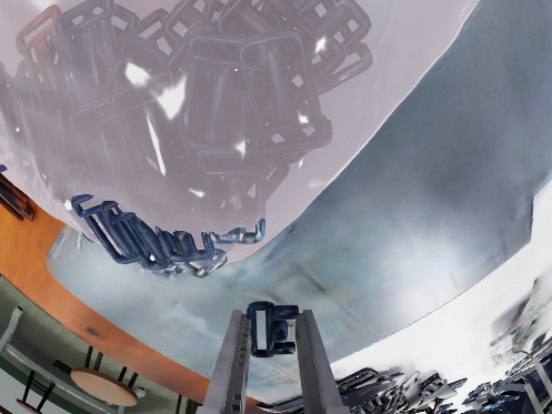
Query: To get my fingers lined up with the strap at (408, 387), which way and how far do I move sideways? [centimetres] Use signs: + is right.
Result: 13.1
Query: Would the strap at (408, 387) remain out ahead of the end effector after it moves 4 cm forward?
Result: Yep.
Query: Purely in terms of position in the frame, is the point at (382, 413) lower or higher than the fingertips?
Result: Lower.
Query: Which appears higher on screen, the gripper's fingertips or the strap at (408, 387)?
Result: The gripper's fingertips.
